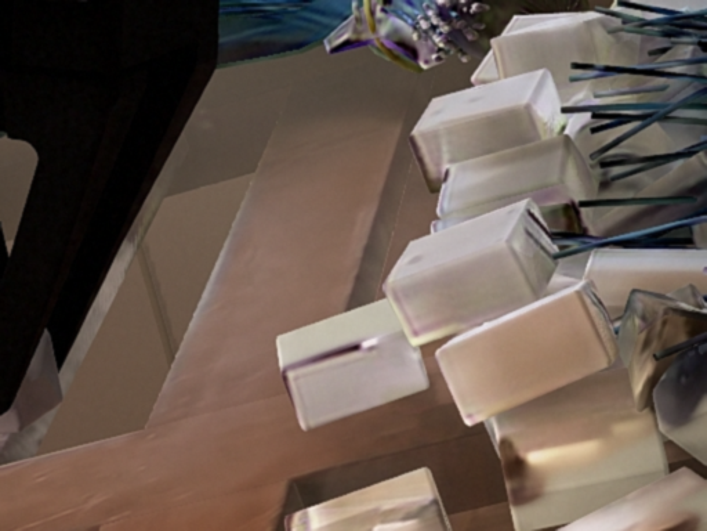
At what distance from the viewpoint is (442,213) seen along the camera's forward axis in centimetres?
62.2

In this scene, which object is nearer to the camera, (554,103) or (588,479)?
(588,479)

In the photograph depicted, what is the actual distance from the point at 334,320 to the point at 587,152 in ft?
0.243

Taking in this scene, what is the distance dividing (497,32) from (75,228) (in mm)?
306

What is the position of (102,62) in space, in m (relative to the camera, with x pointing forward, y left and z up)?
(0.478, 0.046, 0.037)

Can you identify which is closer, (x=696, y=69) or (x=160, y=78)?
(x=160, y=78)

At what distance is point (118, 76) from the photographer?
48.4 centimetres

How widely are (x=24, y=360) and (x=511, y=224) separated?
12.4cm

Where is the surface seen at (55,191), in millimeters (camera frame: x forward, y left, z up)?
(492, 56, 14)

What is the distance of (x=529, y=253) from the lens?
0.579 metres

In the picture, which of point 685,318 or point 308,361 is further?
point 308,361

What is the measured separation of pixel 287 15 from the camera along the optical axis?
880mm

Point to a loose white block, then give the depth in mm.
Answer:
(316, 385), 621 mm

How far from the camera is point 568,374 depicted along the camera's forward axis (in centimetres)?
52.0

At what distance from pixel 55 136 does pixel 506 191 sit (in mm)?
158

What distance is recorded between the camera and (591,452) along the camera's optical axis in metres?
0.522

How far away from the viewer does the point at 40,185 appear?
0.493 metres

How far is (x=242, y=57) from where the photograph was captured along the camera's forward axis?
0.896 meters
